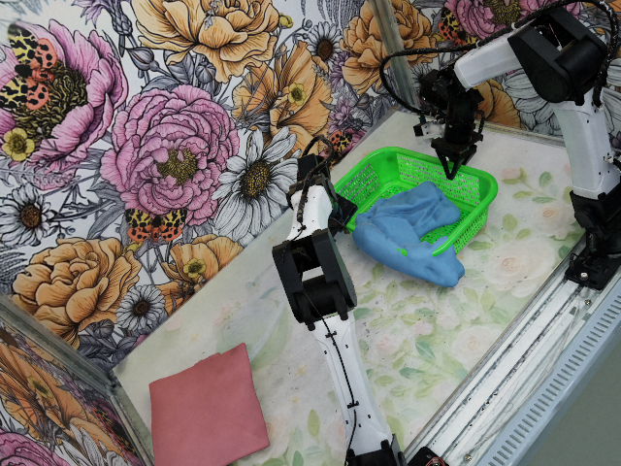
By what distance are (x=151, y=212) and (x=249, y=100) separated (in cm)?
37.2

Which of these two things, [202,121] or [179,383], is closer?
[179,383]

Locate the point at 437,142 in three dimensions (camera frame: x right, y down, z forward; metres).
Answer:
(0.273, -0.195, 1.072)

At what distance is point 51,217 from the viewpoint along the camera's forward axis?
1.07 meters

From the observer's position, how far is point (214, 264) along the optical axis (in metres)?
1.37

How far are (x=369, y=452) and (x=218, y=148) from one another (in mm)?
832

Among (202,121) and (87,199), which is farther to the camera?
(202,121)

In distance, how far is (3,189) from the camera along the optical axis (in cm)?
100.0

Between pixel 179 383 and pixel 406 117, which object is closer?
pixel 179 383

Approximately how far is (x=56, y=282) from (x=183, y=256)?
12.03 inches

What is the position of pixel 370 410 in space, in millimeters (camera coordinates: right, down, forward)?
(84, 250, 703)

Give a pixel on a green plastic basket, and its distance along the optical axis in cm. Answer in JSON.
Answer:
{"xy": [382, 161], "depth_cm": 128.2}

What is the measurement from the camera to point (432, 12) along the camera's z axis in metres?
1.29

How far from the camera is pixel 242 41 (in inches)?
47.20

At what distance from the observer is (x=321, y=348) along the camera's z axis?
0.73 metres

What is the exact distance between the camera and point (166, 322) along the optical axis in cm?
128.8

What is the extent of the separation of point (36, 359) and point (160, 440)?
0.32 m

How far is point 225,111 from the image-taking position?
1.24 meters
